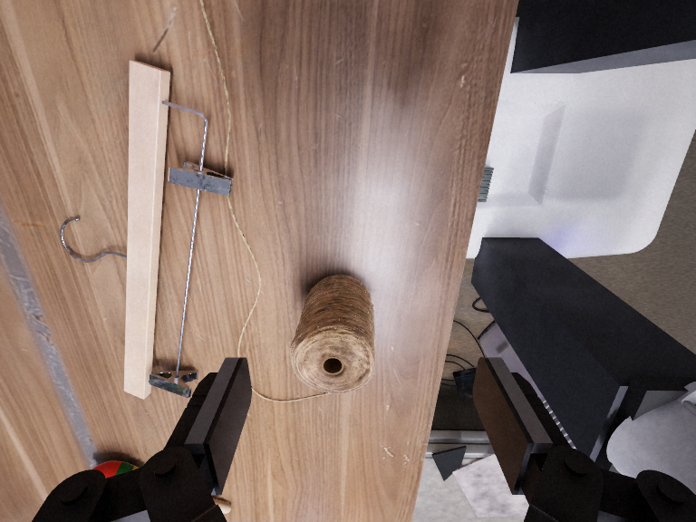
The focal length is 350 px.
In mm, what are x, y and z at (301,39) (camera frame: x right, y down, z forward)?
(-36, -173, 272)

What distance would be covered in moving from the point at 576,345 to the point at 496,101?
0.385 m

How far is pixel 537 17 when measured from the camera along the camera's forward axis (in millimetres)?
609

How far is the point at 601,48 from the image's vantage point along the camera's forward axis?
451 mm

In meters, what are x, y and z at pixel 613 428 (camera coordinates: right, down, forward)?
(0.333, 0.210, 0.437)

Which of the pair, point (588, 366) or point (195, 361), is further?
point (588, 366)

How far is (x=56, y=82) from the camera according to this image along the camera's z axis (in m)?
0.288

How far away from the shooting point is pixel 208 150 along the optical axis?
1.011 feet

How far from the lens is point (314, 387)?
0.944 ft

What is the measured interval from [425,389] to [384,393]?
4.9 cm

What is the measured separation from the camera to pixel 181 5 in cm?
26.4

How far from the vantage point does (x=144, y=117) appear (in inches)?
11.03

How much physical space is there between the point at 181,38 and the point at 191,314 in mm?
260

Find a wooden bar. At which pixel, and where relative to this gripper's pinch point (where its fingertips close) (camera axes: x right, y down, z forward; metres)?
(143, 228), offset (-0.194, -0.070, 0.184)

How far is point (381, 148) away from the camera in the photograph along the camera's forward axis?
304 mm

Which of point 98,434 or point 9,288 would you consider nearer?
point 9,288

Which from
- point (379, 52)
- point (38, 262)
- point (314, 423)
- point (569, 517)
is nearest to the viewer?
point (569, 517)

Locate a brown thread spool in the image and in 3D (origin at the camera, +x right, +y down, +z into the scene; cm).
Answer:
[328,339], at (-1.5, 6.0, 26.7)

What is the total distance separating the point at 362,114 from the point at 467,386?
145.2 cm
